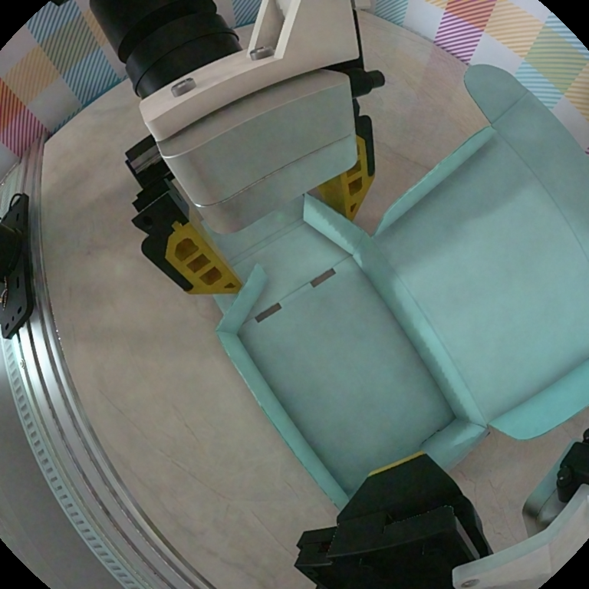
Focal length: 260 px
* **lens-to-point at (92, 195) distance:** 21.7 centimeters
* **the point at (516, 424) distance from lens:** 9.3 centimeters
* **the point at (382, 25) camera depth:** 29.9 centimeters
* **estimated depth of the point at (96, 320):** 18.5 centimeters
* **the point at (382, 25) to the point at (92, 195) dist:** 57.7 centimeters
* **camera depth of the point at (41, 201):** 22.6 centimeters
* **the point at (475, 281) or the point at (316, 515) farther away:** the point at (316, 515)
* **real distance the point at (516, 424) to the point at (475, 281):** 8.3 centimeters
